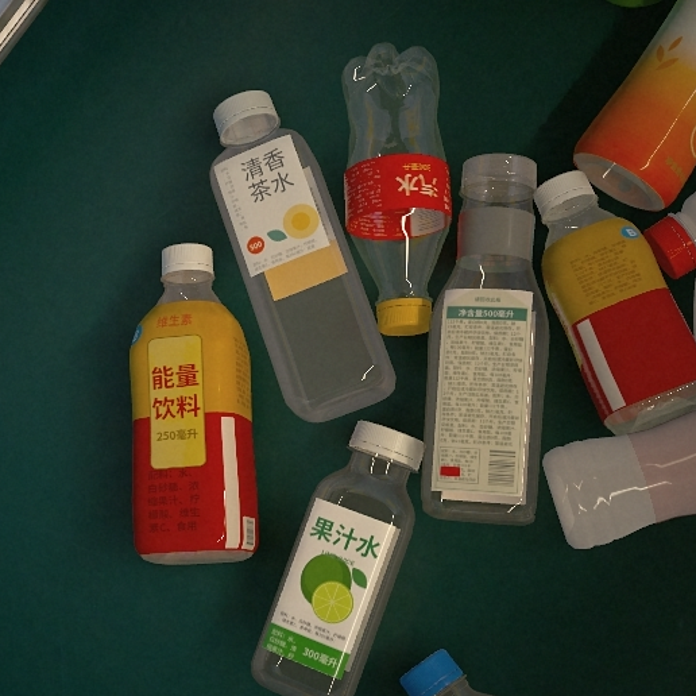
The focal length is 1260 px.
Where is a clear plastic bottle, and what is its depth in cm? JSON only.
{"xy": [363, 572], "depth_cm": 66.4}
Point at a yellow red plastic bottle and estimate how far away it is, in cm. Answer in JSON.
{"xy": [192, 502], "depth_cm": 68.4}
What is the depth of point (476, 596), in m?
0.697
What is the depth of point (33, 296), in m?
0.806
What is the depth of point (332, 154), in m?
0.764
